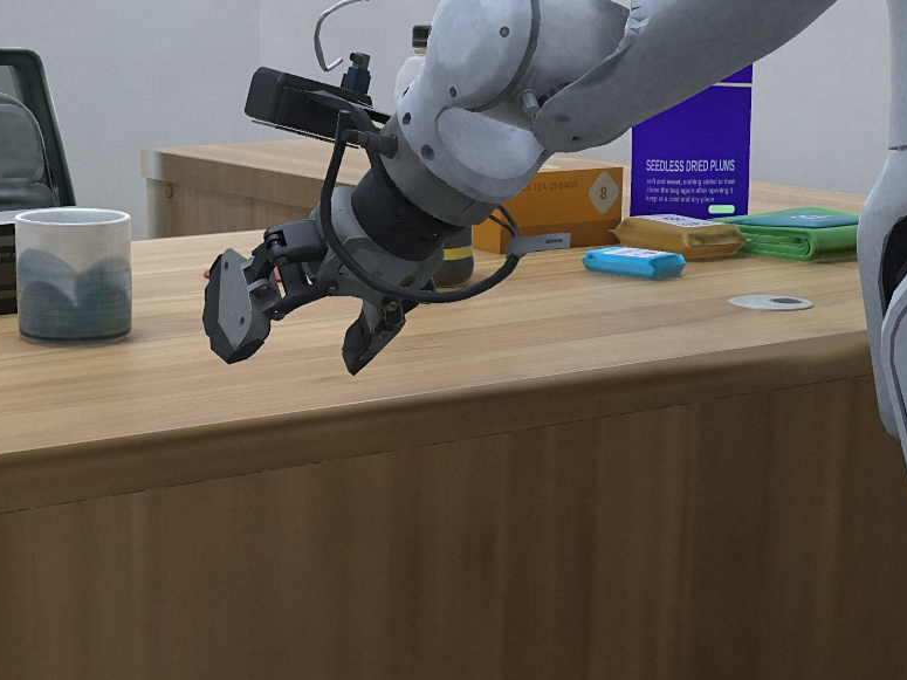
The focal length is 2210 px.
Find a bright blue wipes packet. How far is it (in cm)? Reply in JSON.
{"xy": [644, 260], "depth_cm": 202.7}
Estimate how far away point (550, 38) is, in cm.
109.8
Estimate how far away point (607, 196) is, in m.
2.235
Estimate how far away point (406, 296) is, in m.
1.169
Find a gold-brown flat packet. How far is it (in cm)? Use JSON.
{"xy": [687, 238], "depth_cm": 214.3}
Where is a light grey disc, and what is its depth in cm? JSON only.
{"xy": [778, 301], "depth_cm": 191.6}
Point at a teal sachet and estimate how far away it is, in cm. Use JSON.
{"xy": [801, 222], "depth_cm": 217.0}
